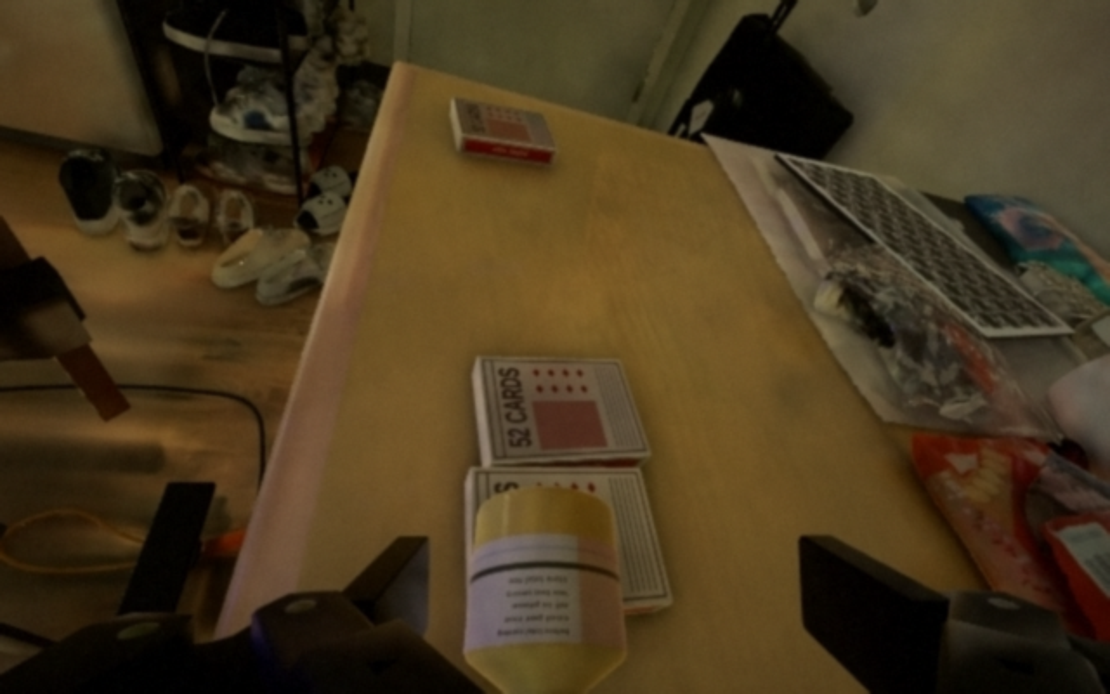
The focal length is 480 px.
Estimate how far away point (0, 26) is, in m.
1.026
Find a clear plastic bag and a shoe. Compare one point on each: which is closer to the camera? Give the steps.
Clear plastic bag: pixel (883, 297), depth ≈ 39.2 cm
Shoe: pixel (276, 287), depth ≈ 115.4 cm
Compare the depths: 39.2 < 115.4
Closer: clear plastic bag
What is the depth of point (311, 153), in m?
1.518
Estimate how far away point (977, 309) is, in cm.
44.3
